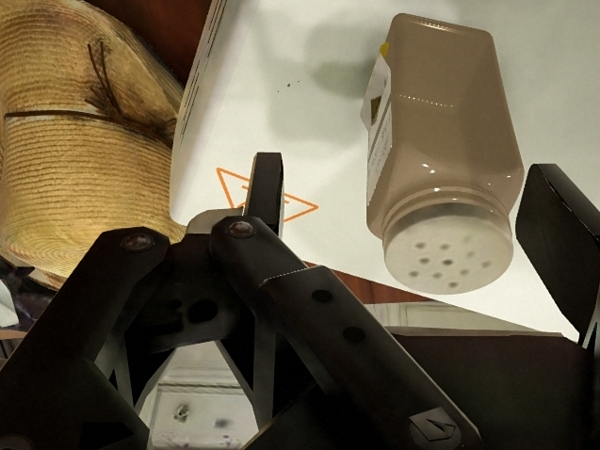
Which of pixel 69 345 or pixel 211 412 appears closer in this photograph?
pixel 69 345

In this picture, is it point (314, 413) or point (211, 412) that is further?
point (211, 412)

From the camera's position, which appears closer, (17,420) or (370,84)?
(17,420)

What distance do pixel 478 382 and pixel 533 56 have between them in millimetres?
203

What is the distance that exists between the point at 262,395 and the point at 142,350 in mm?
26

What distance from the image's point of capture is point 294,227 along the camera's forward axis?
0.344 metres

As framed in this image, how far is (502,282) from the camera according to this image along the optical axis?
0.369 metres

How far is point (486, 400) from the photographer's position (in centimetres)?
8.7

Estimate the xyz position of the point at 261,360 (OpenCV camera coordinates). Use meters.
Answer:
(-0.006, 0.023, 0.106)

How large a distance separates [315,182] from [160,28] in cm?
24.1

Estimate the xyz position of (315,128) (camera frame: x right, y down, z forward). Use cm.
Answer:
(0.7, -4.5, 29.2)

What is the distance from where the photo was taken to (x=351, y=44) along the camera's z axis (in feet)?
0.849

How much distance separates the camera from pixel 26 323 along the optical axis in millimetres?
807

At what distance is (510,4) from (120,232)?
190mm

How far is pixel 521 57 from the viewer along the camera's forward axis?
25.8cm

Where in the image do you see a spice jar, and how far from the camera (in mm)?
(445, 144), 195 mm

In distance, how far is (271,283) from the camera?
0.321ft

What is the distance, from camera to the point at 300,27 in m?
0.254
